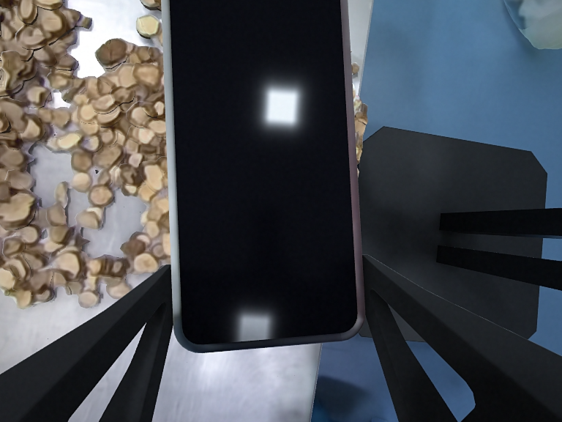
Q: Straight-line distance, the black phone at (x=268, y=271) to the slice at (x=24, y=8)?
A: 23.8cm.
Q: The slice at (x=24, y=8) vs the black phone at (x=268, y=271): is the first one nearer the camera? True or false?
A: False.
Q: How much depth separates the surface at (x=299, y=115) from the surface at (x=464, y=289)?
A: 62.8cm.
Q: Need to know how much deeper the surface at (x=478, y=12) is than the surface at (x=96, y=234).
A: 89.0cm.
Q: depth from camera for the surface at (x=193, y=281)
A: 10.1cm.
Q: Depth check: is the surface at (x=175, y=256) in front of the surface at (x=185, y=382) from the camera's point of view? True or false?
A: True.
